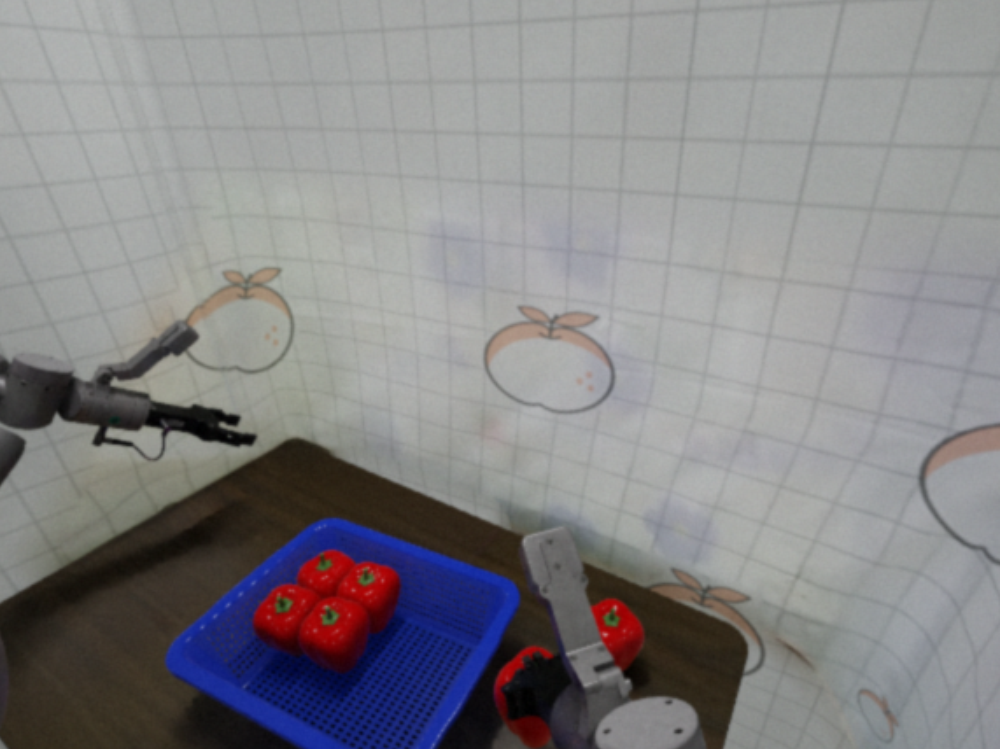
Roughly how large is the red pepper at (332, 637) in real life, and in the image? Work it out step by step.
True size ≈ 9.0 cm
Edges: (322, 668), (345, 600)
Size in pixels = sqrt((345 - 322)^2 + (668 - 600)^2) = 72 px
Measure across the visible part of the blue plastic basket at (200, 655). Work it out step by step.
True size ≈ 27.1 cm
Edges: (282, 737), (396, 539)
Size in pixels = sqrt((396 - 282)^2 + (737 - 539)^2) = 228 px
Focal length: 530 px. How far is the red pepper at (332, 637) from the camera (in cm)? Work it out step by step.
Distance = focal length * true size / size in pixels = 530 * 9.0 / 72 = 66.2 cm
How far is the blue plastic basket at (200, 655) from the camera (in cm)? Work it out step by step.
Distance = focal length * true size / size in pixels = 530 * 27.1 / 228 = 63.0 cm
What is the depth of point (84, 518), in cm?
88.1
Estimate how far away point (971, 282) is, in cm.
54.8
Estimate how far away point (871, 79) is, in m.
0.510
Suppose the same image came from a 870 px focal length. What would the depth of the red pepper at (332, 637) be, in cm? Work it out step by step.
Distance = focal length * true size / size in pixels = 870 * 9.0 / 72 = 108.8 cm
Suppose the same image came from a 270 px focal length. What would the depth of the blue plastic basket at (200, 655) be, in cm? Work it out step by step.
Distance = focal length * true size / size in pixels = 270 * 27.1 / 228 = 32.1 cm
